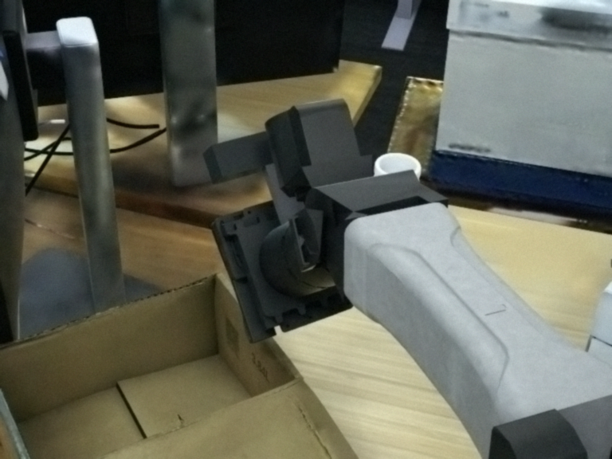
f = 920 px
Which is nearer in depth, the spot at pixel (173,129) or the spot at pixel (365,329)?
the spot at pixel (365,329)
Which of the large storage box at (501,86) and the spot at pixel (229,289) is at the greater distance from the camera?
the large storage box at (501,86)
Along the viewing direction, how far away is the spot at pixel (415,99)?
169 centimeters
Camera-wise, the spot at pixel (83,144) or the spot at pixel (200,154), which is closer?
the spot at pixel (83,144)
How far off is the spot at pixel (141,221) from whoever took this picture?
128 centimeters
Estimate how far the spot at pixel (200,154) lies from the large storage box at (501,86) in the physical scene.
45 centimeters
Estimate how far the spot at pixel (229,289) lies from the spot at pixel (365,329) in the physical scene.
19 centimeters
